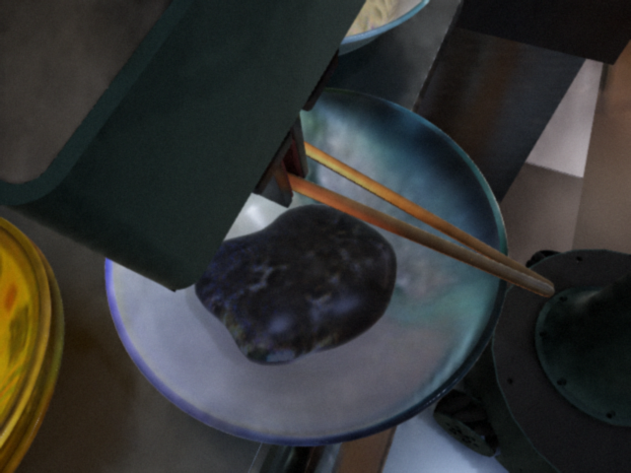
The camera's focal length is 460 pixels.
In this image, the depth of the long wooden chopstick at [319, 196] is roughly 224 mm.
A string stretched from the long wooden chopstick at [319, 196] to the spot at [538, 215] would measure 1212 mm.
The straight-line distance between the spot at [527, 249] and the white bowl at [360, 39] is 1032 mm.
The white bowl at [360, 39] sits 351 mm from the camera.
The depth of the spot at [477, 175] is 282 mm.
Between the spot at [527, 249] and the spot at [250, 36], the more distant from the lens is the spot at [527, 249].
